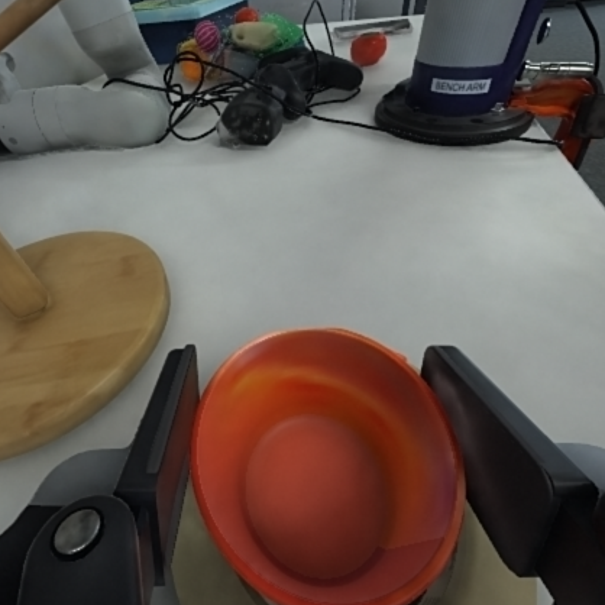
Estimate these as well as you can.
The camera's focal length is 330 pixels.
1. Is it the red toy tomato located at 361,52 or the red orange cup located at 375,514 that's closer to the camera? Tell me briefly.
I'd say the red orange cup.
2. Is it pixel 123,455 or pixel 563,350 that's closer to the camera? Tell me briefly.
I'd say pixel 123,455.
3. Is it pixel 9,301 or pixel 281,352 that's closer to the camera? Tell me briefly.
I'd say pixel 281,352.
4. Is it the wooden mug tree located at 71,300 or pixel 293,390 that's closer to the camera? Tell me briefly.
I'd say pixel 293,390.
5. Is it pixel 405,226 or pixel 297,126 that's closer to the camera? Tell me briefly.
I'd say pixel 405,226.
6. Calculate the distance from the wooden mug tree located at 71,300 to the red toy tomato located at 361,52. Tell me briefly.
It comes to 592 millimeters.
